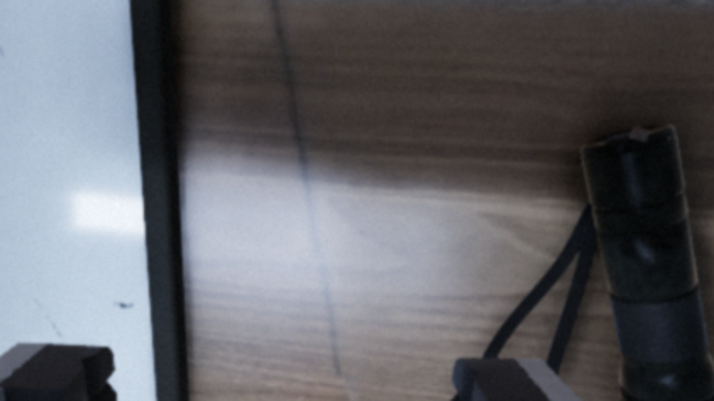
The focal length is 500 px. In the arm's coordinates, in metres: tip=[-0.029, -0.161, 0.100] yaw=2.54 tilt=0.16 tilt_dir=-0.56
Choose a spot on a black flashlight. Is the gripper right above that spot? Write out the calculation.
Black flashlight: at (665, 398)
Where the gripper would land: (343, 246)
Offset right in the image ≈ 0.109 m
Offset up in the image ≈ -0.034 m
Image right, in the arm's axes = (cos(yaw), sin(yaw)) = (cos(2.54), sin(2.54)) = (-0.824, 0.566)
Image up, in the arm's axes = (-sin(yaw), cos(yaw)) = (-0.566, -0.824)
Move = offset right × image right + offset up × image up = 0.109 × (-0.824, 0.566) + (-0.034) × (-0.566, -0.824) = (-0.071, 0.090) m
Target = tip + move = (-0.029, -0.161) + (-0.071, 0.090) = (-0.100, -0.071) m
Distance to move = √((-0.071)² + 0.090²) = 0.115 m
Lined up (within 0.02 m)? 0.115 ≥ 0.02, so no
